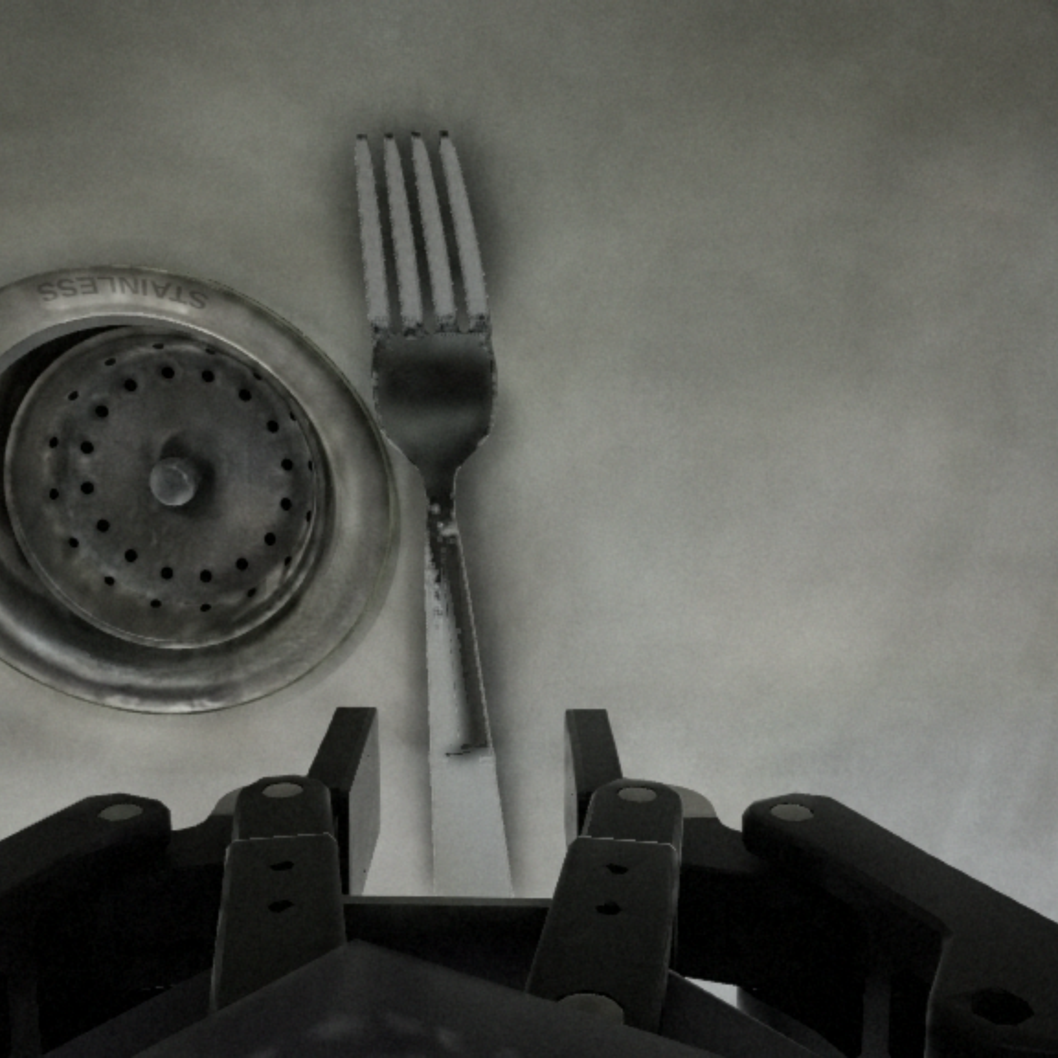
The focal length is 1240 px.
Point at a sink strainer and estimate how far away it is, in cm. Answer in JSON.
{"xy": [133, 482], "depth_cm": 31.9}
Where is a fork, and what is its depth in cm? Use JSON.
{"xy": [438, 370], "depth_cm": 26.5}
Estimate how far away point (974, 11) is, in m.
0.229
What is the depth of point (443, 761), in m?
0.305
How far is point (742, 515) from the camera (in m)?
0.280
